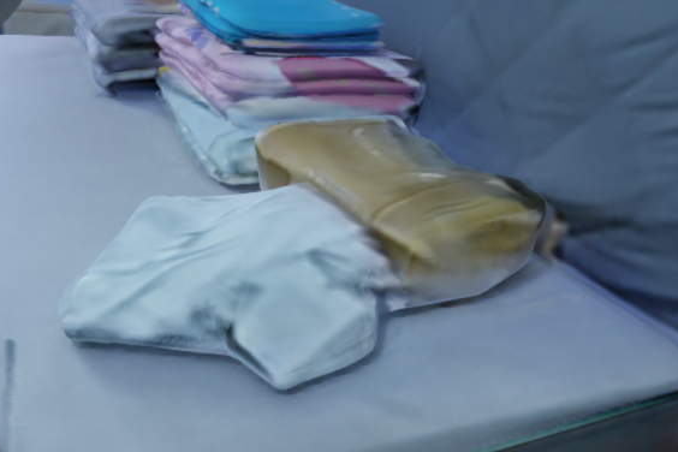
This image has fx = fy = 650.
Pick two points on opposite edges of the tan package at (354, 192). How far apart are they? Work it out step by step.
True size ≈ 35.9 cm
Edge pixels: (254, 145), (519, 269)
Apparent size = √((519 - 254)² + (269 - 145)²) = 293 px
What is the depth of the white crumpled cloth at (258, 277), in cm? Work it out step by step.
True size ≈ 26.9 cm
Edge pixels: (111, 242), (395, 310)
Apparent size = √((395 - 111)² + (310 - 242)²) = 292 px
Distance from the camera = focal length × true size / apparent size = 650 × 26.9 / 292 = 59.9 cm
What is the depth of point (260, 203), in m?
0.643
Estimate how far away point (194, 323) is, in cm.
53.1
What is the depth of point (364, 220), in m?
0.658
